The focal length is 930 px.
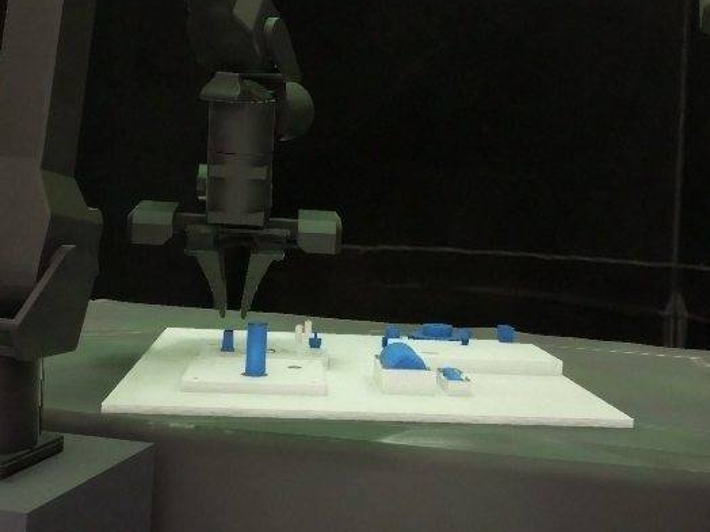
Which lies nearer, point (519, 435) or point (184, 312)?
point (519, 435)

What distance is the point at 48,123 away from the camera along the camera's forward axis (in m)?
0.54

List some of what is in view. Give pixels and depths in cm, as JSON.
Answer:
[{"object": "thick blue cylinder", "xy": [408, 358], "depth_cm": 74.0}, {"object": "blue peg", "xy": [256, 345], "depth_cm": 73.7}, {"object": "white task board", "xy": [333, 375], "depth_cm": 80.5}]

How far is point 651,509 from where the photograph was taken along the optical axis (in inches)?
22.26

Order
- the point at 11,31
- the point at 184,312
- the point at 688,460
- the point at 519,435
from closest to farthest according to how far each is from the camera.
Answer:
1. the point at 11,31
2. the point at 688,460
3. the point at 519,435
4. the point at 184,312

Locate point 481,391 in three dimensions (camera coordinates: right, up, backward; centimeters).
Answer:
(10.4, -10.3, -76.6)

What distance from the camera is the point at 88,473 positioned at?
1.728 ft

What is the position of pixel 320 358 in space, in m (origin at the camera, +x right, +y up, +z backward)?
(-0.031, -0.083, -0.843)

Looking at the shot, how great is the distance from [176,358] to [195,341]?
98mm

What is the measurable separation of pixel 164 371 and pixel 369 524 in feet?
0.85

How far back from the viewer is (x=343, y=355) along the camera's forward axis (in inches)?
35.95

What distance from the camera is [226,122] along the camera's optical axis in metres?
0.79

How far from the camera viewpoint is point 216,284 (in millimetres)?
838

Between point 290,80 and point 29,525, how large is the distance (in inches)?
18.53

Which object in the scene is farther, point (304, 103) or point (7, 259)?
point (304, 103)

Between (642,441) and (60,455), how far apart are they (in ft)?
1.26

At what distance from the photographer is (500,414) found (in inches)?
26.93

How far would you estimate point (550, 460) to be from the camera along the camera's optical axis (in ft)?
1.92
